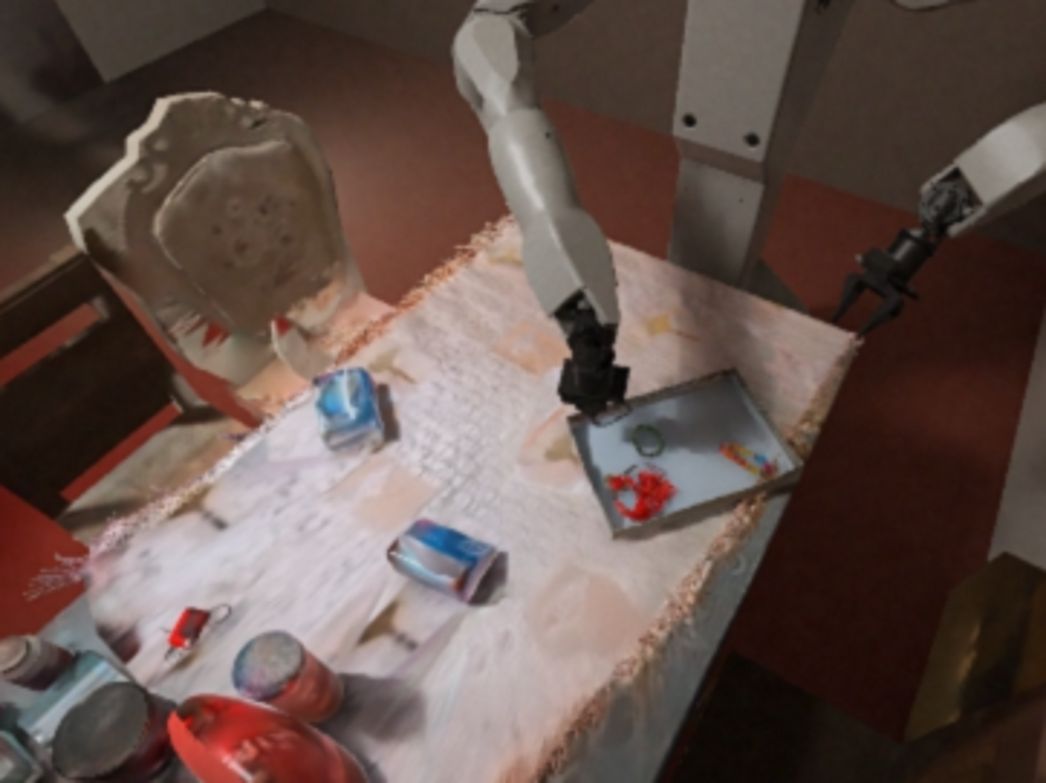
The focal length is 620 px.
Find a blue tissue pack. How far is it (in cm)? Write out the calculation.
Pixel: (342, 394)
Opposite edges: (318, 413), (377, 401)
Size in the image = sqrt((377 - 318)**2 + (413 - 401)**2) = 60 px
Real size ~ 9.7 cm
Distance from the camera = focal length * real size / size in the image = 620 * 9.7 / 60 = 100.2 cm
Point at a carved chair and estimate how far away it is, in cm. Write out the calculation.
Pixel: (290, 281)
Opposite edges: (150, 321), (325, 159)
Size in the image = sqrt((325 - 150)**2 + (321 - 159)**2) = 238 px
Real size ~ 53.8 cm
Distance from the camera = focal length * real size / size in the image = 620 * 53.8 / 238 = 140.2 cm
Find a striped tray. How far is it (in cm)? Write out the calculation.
Pixel: (720, 417)
Opposite edges: (586, 479), (771, 420)
Size in the image = sqrt((771 - 586)**2 + (479 - 420)**2) = 194 px
Real size ~ 33.3 cm
Distance from the camera = focal length * real size / size in the image = 620 * 33.3 / 194 = 106.4 cm
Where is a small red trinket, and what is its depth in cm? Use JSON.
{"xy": [186, 625], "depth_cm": 86.8}
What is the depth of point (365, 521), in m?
0.981
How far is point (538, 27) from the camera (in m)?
0.957
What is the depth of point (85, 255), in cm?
113.3
